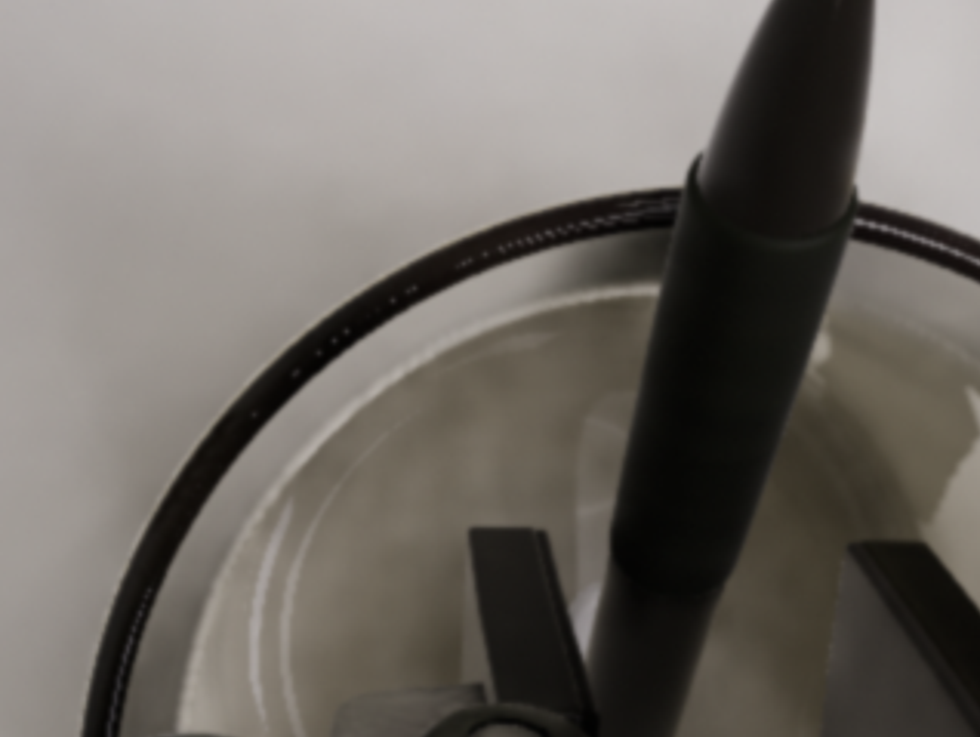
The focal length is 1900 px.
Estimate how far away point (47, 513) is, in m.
0.23
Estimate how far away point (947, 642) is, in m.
0.14
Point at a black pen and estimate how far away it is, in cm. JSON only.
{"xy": [762, 306], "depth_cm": 13.0}
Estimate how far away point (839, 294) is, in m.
0.15
